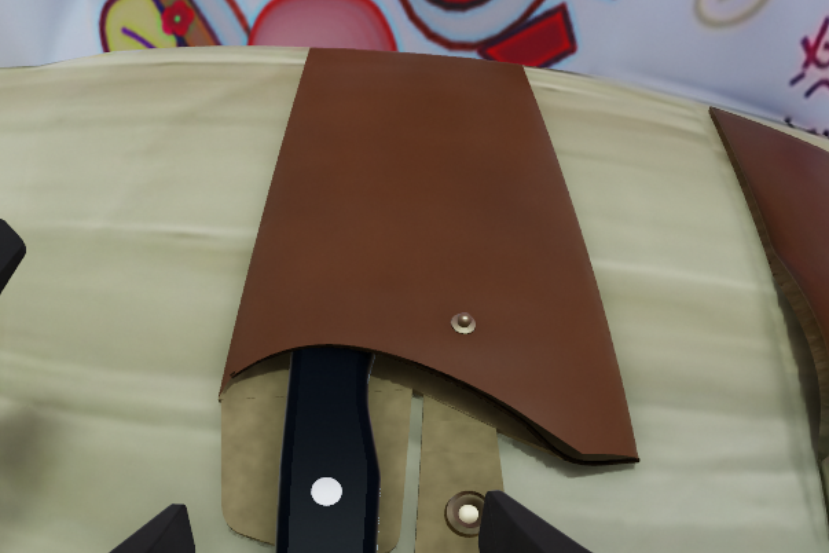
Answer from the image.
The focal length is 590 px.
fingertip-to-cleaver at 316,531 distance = 25mm
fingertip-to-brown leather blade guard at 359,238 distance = 104mm
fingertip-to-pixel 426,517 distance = 41mm
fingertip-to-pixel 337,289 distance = 82mm
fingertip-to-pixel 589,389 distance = 88mm
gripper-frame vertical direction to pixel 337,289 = up
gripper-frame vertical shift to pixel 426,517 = down by 22mm
